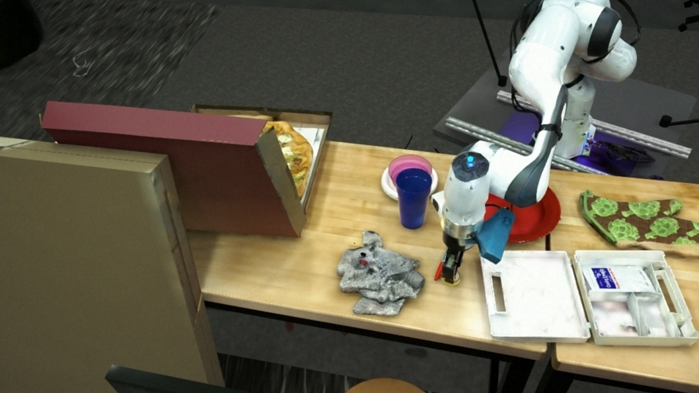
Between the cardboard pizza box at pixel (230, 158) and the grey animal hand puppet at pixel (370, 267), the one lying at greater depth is the grey animal hand puppet.
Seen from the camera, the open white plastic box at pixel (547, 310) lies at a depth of 1.20 metres.
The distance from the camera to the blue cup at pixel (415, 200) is 1.30 metres.
